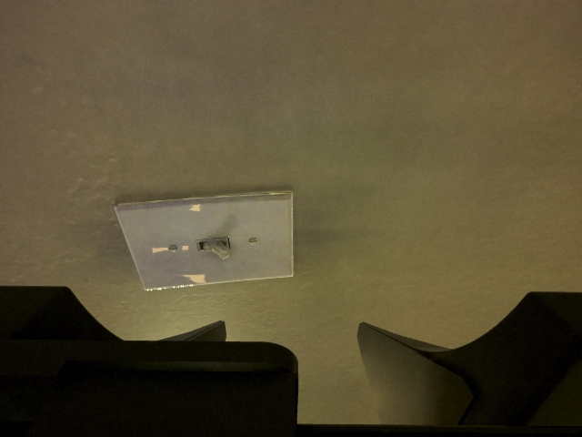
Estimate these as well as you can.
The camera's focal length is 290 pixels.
Q: length the light switch plate please
Report lengths in mm.
A: 122
